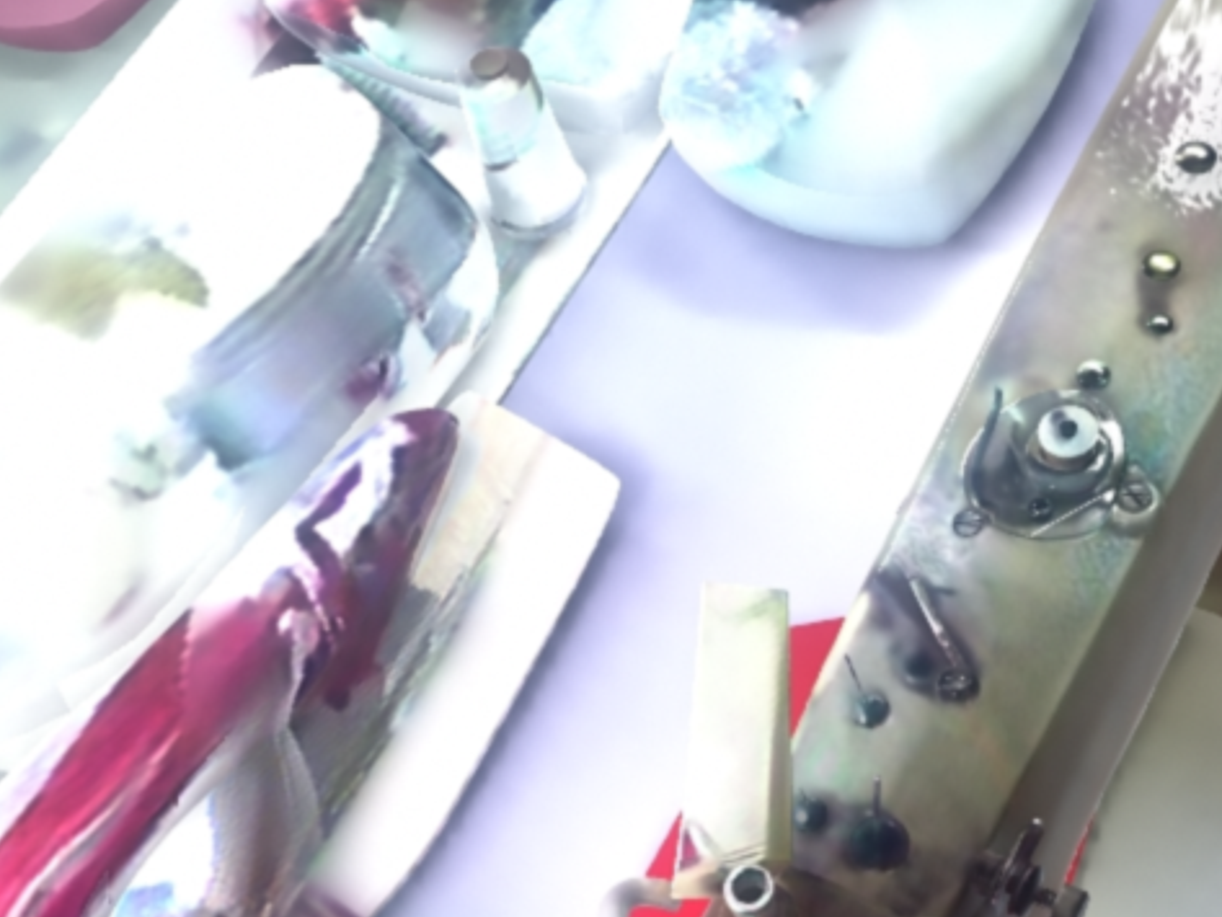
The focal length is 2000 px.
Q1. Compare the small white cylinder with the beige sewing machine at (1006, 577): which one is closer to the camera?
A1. The beige sewing machine.

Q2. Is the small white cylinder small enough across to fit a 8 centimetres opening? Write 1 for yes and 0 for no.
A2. 1

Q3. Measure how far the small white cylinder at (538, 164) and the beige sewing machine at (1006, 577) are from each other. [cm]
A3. 54.0 centimetres.

